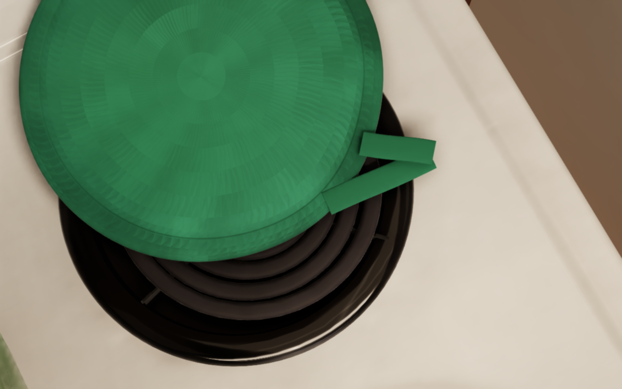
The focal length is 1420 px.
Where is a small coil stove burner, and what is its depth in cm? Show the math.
Location: (312, 239)
Edges: (152, 291), (368, 247)
Apparent size = √((368 - 152)² + (291 - 247)²) = 220 px
Actual size ≈ 11.5 cm
Depth = focal length × actual size / apparent size = 1420 × 11.5 / 220 = 74.2 cm
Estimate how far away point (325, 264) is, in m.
0.73
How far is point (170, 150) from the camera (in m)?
0.74
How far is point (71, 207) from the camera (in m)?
0.73
